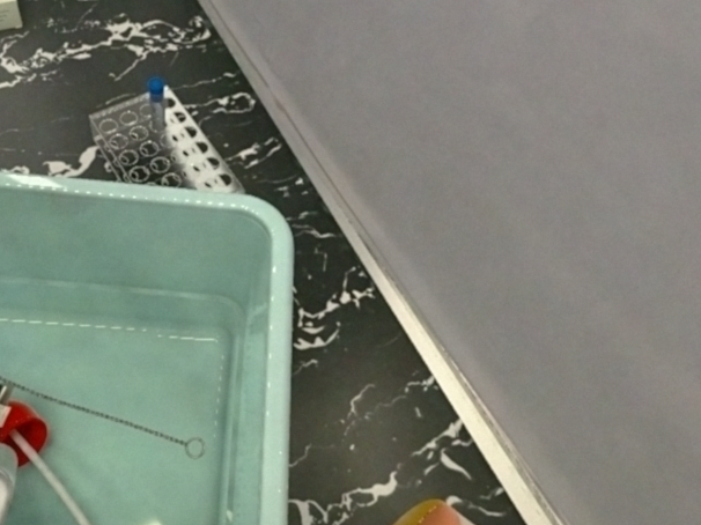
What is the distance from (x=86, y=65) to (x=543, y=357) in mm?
465

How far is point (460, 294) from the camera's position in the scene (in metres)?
0.505

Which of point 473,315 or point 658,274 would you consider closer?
point 658,274

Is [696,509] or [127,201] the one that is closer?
[127,201]

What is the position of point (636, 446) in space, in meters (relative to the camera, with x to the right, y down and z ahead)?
(0.154, 0.098, 0.418)

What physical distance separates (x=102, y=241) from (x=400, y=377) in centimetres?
23.7

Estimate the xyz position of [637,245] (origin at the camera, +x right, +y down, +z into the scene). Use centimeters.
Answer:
(13.6, -1.1, 35.0)

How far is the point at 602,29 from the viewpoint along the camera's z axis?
31.1 cm

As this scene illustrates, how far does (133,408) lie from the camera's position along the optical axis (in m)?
0.452

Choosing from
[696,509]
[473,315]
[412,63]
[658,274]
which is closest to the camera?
[658,274]

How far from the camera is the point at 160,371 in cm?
46.7

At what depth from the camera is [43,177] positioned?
35.9 cm

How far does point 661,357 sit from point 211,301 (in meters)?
0.264

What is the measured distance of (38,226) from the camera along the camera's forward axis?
0.386m

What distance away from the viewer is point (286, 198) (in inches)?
22.25

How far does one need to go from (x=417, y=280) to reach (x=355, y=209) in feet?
0.275

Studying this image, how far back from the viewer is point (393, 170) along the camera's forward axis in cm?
50.9

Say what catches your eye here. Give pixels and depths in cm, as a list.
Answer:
- clear test tube rack (109, 126): 54.9 cm
